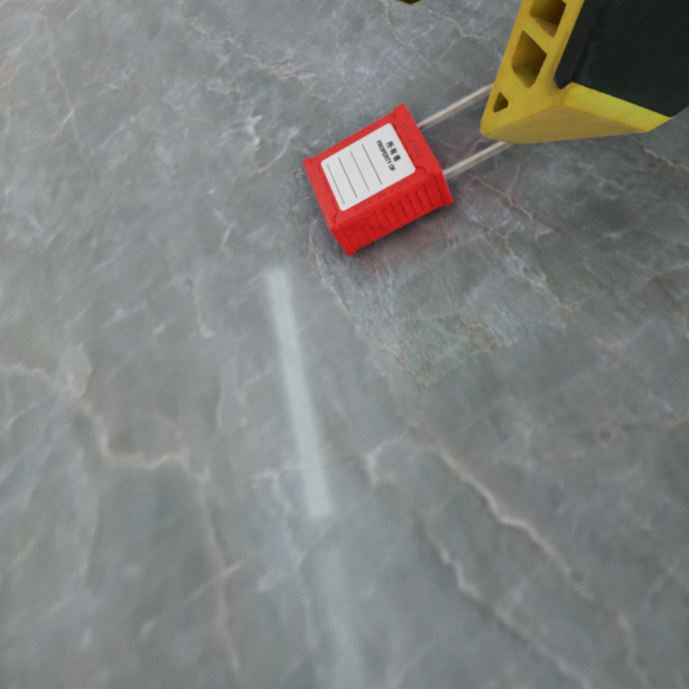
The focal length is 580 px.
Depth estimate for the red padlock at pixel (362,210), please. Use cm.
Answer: 20.6
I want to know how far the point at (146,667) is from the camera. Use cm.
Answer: 19.4
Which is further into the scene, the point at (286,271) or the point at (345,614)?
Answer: point at (286,271)
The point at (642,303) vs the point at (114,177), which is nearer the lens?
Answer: point at (642,303)
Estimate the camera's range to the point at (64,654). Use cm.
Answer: 20.7
